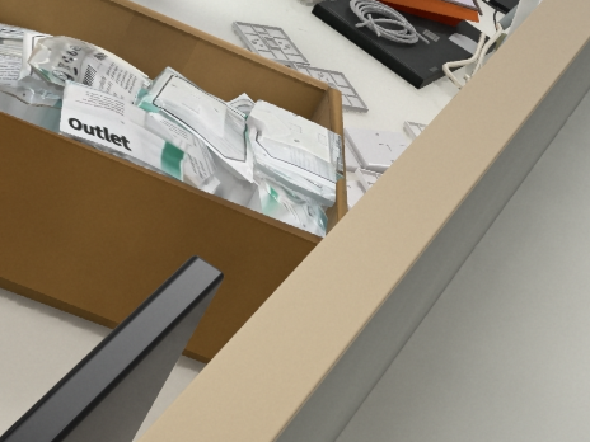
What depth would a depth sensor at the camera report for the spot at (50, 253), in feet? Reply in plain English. 6.8ft, roughly.
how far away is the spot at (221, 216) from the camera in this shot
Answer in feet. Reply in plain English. It's 6.8ft away.
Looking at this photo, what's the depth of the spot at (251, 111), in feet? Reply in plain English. About 7.7ft.
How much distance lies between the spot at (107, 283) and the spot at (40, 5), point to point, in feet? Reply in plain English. Roughly 1.4ft in a straight line.
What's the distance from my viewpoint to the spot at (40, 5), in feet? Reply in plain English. 7.7ft or so.
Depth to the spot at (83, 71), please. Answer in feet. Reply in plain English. Roughly 7.1ft from the viewpoint.
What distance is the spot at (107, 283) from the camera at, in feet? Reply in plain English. It's about 6.8ft away.
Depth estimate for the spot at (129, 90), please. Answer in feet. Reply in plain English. Close to 7.2ft.
